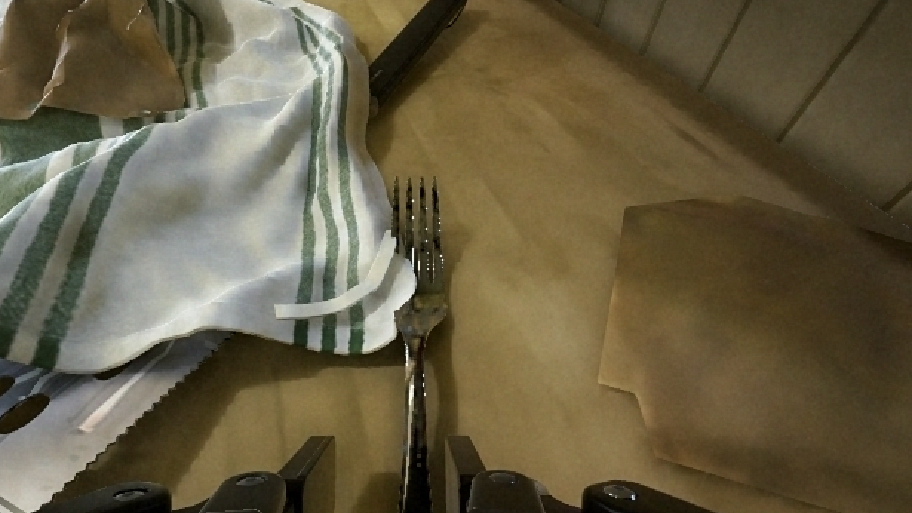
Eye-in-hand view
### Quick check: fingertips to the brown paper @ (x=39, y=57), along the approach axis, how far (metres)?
roughly 0.125 m

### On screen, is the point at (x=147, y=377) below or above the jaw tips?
above

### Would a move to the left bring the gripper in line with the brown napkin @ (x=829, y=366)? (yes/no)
no

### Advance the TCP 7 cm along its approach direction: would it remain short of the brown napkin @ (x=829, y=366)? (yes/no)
no

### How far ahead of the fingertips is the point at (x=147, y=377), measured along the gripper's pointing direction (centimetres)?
roughly 1.7 cm

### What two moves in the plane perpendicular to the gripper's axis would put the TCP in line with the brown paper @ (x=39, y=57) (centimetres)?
23.1 cm to the left / 21.4 cm up

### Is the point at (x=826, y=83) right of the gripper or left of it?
right

